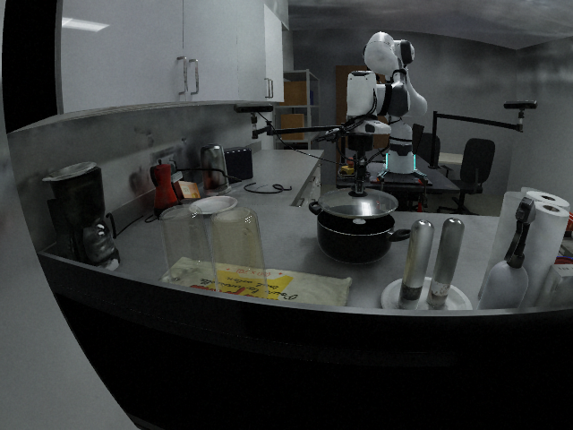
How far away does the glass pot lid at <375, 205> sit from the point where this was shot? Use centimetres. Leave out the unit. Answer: 77.4
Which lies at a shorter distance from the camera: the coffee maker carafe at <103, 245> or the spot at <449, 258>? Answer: spot at <449, 258>
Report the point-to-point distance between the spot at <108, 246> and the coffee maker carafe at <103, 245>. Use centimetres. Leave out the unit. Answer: 2.1
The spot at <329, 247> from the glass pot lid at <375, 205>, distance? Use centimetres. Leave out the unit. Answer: 17.7
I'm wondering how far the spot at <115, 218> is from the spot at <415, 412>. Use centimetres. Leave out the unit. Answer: 125.3
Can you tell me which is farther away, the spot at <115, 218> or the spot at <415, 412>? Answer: spot at <115, 218>
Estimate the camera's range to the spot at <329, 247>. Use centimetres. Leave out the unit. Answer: 81.4
